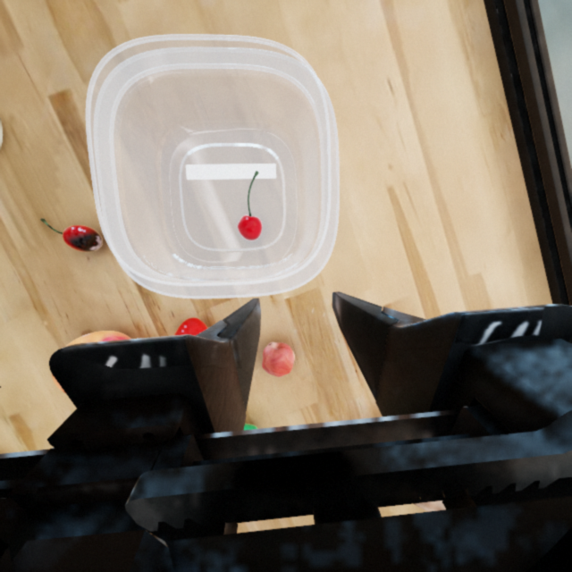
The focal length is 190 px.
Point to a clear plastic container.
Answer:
(186, 137)

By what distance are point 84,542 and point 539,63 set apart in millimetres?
360

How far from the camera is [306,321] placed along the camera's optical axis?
0.199 meters

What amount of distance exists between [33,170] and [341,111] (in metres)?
0.293

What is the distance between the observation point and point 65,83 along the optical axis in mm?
169

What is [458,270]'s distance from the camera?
20.1cm

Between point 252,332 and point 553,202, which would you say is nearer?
point 252,332

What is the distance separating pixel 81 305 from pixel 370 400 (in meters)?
0.317

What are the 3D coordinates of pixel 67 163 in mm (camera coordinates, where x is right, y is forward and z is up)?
(-202, 175, 114)

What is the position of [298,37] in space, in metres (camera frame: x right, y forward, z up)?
(0.011, 0.173, 0.229)

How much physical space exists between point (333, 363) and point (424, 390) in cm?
16.3

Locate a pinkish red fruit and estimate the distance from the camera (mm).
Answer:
[283,357], 172 mm

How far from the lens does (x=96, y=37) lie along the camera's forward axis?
16.6 centimetres

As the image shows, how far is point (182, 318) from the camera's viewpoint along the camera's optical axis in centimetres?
19.3

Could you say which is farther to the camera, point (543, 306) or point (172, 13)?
point (172, 13)

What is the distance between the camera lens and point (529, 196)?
19.5 cm

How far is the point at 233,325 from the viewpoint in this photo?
2.84 inches

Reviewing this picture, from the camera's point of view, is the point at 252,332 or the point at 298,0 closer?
the point at 252,332

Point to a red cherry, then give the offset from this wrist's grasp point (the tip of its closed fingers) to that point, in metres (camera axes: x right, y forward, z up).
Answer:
(253,231), offset (-0.035, 0.050, 0.059)

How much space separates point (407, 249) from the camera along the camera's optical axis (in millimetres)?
196
